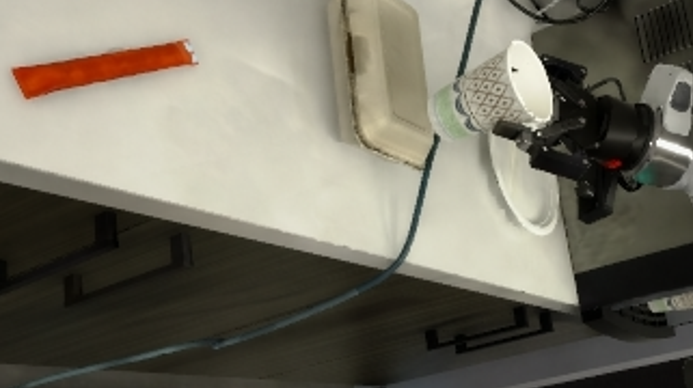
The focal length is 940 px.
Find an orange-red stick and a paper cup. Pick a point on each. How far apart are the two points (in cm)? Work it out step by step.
Orange-red stick: pixel (24, 76), depth ≈ 77.7 cm
Paper cup: pixel (495, 87), depth ≈ 96.0 cm
Gap across the image ≈ 40.2 cm
Depth gap = 96.0 − 77.7 = 18.3 cm
Distance = √(gap across the image² + depth gap²) = √(40.2² + 18.3²) = 44.2 cm
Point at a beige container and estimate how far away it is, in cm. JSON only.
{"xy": [365, 95], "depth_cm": 110.9}
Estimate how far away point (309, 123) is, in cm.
109.9
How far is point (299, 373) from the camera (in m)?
2.050
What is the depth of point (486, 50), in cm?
155.9
